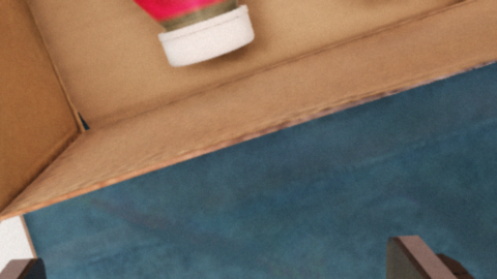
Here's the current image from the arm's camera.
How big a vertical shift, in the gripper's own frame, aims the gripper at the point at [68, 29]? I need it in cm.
5.7 centimeters up
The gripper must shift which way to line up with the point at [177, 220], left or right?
left
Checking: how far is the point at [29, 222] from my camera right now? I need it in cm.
around 32.3 centimeters
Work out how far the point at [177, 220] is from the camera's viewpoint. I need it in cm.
around 32.6 centimeters
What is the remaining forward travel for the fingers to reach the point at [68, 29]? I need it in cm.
around 16.1 centimeters
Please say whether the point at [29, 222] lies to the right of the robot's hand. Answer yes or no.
no
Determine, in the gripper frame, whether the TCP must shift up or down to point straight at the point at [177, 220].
down
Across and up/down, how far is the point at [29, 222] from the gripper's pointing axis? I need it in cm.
10.3 centimeters left, then 4.9 centimeters down
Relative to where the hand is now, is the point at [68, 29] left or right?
left
